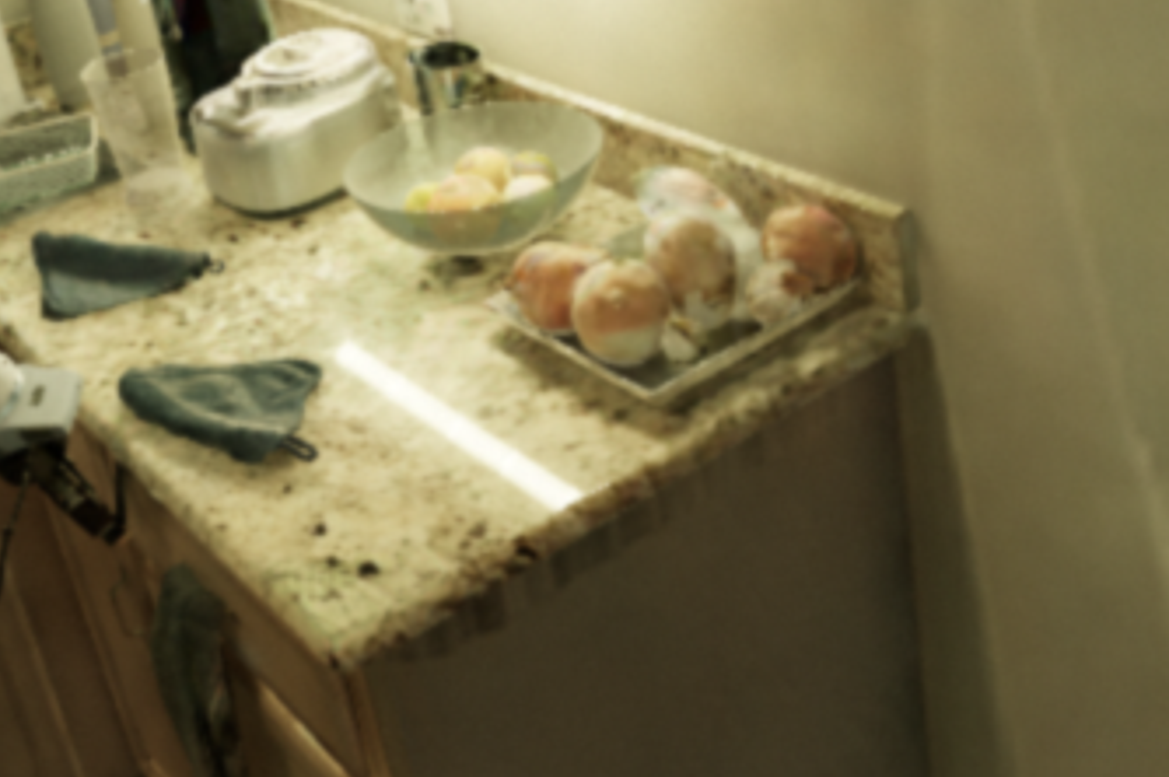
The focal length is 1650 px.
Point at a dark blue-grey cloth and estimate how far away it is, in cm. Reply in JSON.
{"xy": [222, 418], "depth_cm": 156.9}
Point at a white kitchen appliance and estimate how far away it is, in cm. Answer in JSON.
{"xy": [288, 141], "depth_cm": 193.3}
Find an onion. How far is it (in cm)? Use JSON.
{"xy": [698, 271], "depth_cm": 153.2}
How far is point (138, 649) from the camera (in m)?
2.021
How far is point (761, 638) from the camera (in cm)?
163.1
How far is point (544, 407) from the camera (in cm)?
152.7
